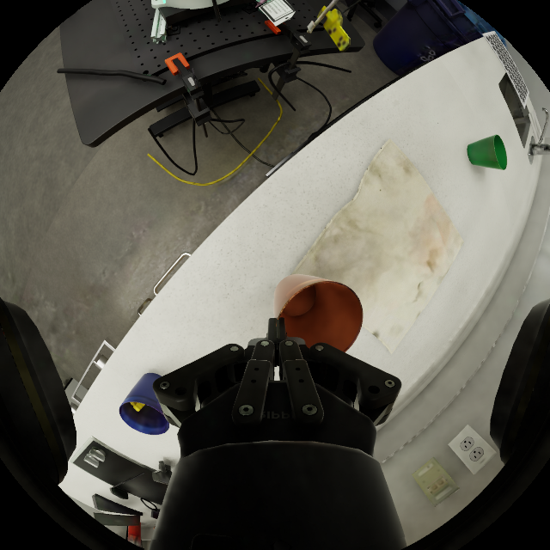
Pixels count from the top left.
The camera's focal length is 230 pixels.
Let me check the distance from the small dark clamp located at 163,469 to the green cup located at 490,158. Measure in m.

0.974m.

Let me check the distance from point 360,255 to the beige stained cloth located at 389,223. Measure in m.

0.074m.

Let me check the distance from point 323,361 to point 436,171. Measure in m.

0.422m.

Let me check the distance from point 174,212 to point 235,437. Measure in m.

1.162m.

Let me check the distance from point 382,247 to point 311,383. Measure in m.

0.301m.

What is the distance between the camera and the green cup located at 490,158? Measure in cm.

27.0cm.

